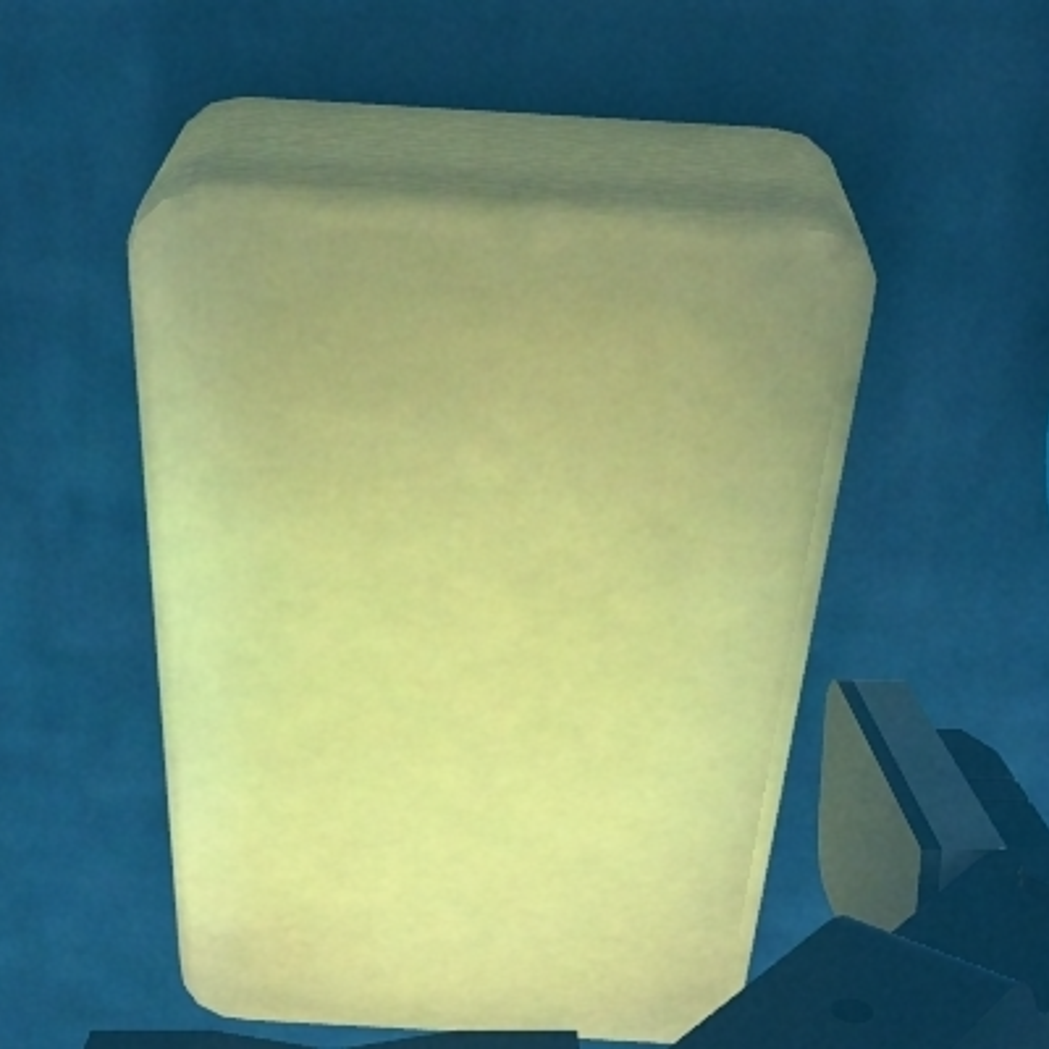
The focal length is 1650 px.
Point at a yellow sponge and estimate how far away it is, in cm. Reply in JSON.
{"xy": [376, 609], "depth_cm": 17.3}
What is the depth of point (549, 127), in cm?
16.7
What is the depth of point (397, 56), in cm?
17.0
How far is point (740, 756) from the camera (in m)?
0.182
